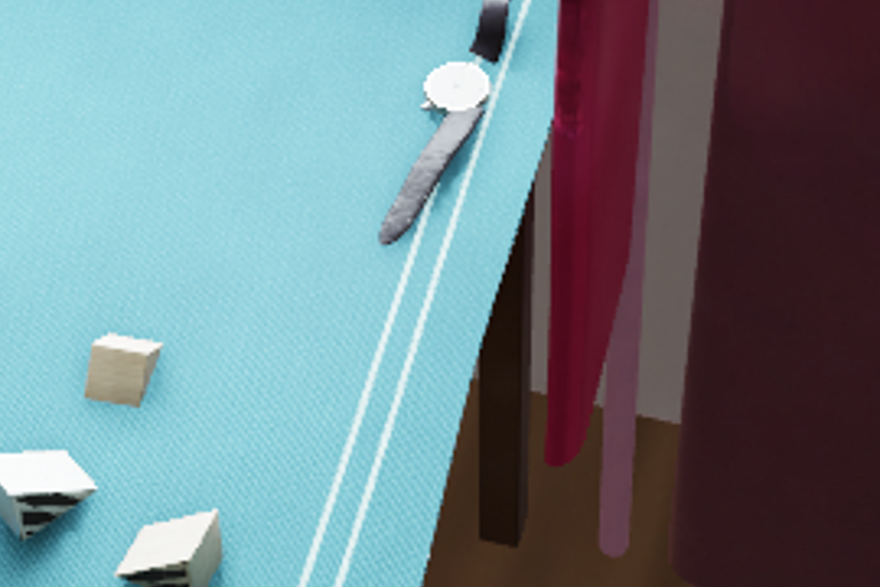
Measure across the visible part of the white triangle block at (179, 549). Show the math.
Actual size ≈ 4.0 cm
Opposite edges: (143, 531), (218, 569)
Apparent size = sqrt((218 - 143)^2 + (569 - 531)^2) = 84 px
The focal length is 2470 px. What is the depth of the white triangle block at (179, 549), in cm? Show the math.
Distance = focal length * actual size / apparent size = 2470 * 4.0 / 84 = 117.6 cm
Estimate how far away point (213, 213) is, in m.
1.252
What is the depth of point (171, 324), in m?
1.205
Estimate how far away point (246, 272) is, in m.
1.228
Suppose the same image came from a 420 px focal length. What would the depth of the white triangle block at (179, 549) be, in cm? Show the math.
Distance = focal length * actual size / apparent size = 420 * 4.0 / 84 = 20.0 cm
